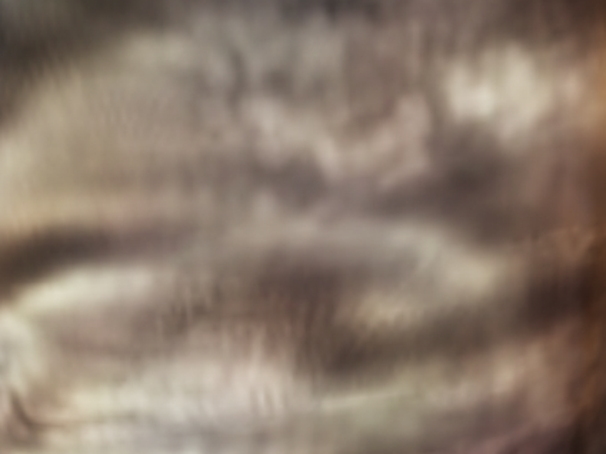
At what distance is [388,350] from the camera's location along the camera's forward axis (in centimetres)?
7.8

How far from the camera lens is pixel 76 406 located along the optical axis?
0.280 ft

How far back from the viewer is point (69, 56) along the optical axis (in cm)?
7.6

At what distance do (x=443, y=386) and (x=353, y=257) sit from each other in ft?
0.05

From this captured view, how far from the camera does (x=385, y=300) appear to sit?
7.7 centimetres

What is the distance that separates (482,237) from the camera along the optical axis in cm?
7.5

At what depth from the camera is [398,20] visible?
70 mm

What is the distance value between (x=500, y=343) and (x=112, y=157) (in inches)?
1.50

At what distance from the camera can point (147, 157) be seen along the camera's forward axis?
76 mm

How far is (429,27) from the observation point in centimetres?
7.0

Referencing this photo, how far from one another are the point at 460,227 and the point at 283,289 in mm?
16

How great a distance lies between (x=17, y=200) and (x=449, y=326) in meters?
0.04

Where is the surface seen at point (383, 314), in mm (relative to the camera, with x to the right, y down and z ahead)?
(7, 8, 77)

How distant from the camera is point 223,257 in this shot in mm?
77

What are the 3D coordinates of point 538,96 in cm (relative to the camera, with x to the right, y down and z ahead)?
(2.0, -1.1, 7.1)

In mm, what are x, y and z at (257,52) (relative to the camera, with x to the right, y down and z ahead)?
(-4, -14, 72)
